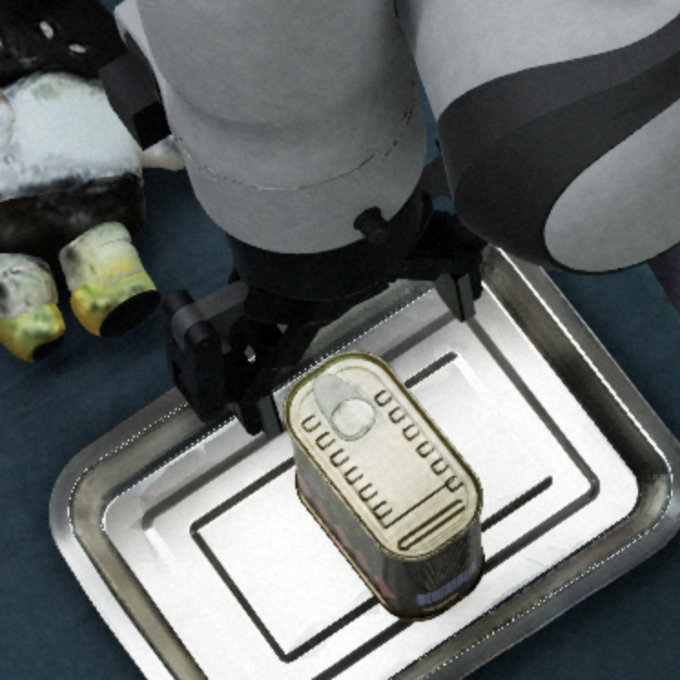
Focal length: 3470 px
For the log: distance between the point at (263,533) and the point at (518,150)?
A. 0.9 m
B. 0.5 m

B

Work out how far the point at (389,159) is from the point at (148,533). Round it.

0.4 m

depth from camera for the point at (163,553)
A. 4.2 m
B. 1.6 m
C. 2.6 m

B

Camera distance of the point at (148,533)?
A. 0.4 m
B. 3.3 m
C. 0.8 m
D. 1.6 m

D

